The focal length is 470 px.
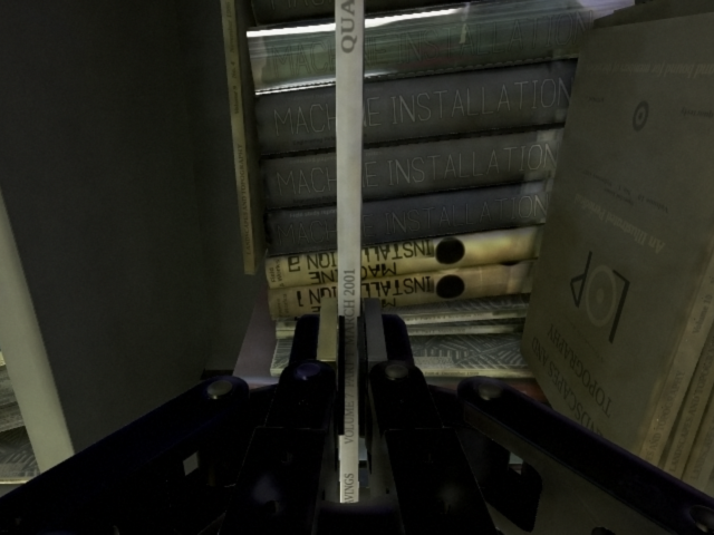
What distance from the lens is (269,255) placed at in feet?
1.281

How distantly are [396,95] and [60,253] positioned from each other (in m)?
0.239

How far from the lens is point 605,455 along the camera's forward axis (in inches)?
3.13

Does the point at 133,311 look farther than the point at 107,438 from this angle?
Yes

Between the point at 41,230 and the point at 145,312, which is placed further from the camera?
the point at 145,312

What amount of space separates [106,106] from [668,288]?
0.355 meters

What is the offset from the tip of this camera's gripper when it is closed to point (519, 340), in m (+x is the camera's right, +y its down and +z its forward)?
(0.145, 0.046, 0.271)

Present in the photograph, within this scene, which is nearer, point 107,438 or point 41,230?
point 107,438

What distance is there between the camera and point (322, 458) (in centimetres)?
7.2

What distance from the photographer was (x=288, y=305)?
0.394 meters

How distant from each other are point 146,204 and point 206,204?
14.2 centimetres

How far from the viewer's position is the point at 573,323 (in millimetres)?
305

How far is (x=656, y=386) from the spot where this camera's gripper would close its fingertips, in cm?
16.9

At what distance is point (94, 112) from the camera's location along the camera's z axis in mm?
304

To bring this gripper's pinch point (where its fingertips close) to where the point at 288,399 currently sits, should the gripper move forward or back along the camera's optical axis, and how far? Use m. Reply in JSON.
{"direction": "back", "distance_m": 0.055}

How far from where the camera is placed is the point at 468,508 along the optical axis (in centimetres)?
6.3

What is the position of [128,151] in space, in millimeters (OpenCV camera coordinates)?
(-176, -90, 355)

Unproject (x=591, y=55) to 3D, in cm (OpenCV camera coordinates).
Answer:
(14.4, -13.1, 29.2)

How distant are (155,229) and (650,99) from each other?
37.1 cm

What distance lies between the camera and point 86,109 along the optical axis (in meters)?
0.295

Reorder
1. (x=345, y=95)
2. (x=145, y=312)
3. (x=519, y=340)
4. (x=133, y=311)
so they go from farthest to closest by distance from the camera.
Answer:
1. (x=519, y=340)
2. (x=145, y=312)
3. (x=133, y=311)
4. (x=345, y=95)

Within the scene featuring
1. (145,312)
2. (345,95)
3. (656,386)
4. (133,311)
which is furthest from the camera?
(145,312)

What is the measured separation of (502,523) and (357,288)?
62 millimetres

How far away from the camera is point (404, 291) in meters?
0.392

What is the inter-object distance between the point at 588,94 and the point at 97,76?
318 mm

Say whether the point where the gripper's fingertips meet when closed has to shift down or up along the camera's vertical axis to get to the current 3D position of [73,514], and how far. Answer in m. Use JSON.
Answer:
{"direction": "down", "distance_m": 0.018}

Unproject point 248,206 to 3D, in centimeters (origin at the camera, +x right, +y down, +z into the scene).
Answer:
(-7.7, -4.3, 33.0)
